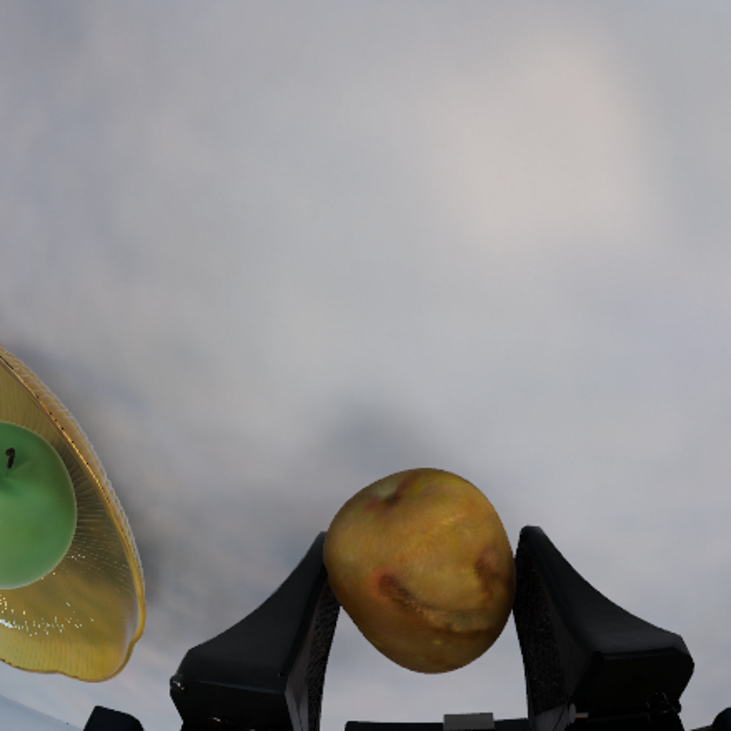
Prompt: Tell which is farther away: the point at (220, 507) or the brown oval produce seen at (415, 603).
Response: It's the point at (220, 507).

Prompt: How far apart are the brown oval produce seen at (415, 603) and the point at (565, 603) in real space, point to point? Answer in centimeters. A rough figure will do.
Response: My estimate is 4cm.

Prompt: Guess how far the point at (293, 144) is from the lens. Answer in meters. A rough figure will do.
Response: 0.18m from the camera.

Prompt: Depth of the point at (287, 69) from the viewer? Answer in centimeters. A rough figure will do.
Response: Approximately 18cm.

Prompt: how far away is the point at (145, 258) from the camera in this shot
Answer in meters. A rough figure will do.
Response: 0.21m from the camera.

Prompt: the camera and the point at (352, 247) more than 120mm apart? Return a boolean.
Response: true

